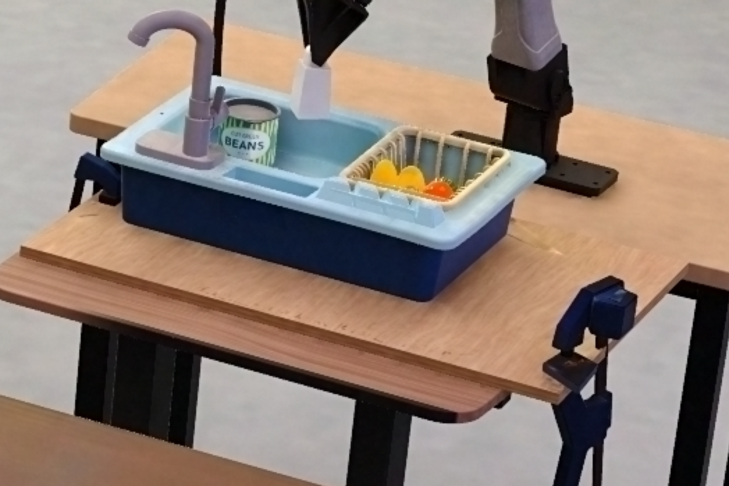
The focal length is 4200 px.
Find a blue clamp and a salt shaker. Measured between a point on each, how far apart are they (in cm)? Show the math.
Blue clamp: at (590, 311), depth ≈ 413.3 cm
Salt shaker: at (308, 105), depth ≈ 435.5 cm
Offset in the image plane ≈ 35.4 cm
Depth offset = 435.5 − 413.3 = 22.2 cm
Distance = √(offset in the image plane² + depth offset²) = √(35.4² + 22.2²) = 41.8 cm
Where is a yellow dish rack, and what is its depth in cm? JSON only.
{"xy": [489, 171], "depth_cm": 433.6}
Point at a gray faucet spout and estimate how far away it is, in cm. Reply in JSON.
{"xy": [175, 17], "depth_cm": 422.6}
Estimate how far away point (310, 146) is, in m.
4.483
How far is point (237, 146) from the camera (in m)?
4.433
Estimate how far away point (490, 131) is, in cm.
482.5
